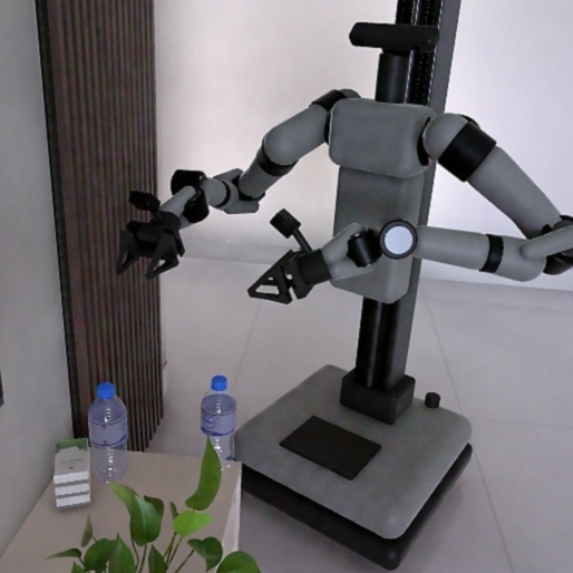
The estimated distance from the green potted plant located at (x=240, y=570) to the small white box located at (x=68, y=460) is 497 mm.
The camera's distance to the clear water bottle located at (x=103, y=447) comes out to 1110 mm.
Going straight from the clear water bottle located at (x=103, y=447) to the spot at pixel (x=210, y=155) covers 2023 mm.
